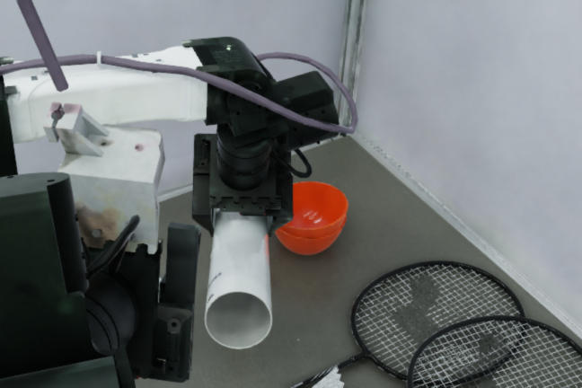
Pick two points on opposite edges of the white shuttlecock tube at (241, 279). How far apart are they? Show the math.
True size: about 6.2 cm
Edges: (209, 276), (270, 283)
Size in the image = sqrt((270 - 209)^2 + (283 - 276)^2) = 61 px
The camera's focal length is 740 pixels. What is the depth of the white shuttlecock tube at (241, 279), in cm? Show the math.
Distance from the camera = focal length * true size / size in the image = 740 * 6.2 / 61 = 75.2 cm
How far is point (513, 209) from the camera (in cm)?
108.4
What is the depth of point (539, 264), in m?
1.071
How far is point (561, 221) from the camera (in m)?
1.008
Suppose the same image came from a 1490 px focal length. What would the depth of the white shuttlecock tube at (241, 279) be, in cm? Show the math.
Distance from the camera = focal length * true size / size in the image = 1490 * 6.2 / 61 = 151.4 cm
